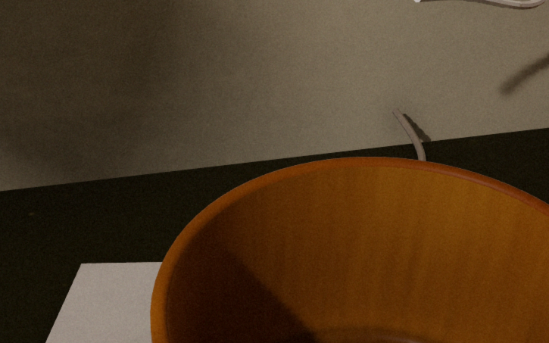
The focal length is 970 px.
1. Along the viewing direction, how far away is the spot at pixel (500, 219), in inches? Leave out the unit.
7.7
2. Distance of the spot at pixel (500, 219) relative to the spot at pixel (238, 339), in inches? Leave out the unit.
2.4
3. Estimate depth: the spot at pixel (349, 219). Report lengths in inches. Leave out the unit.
8.1
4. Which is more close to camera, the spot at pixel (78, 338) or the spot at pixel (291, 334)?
spot at pixel (291, 334)
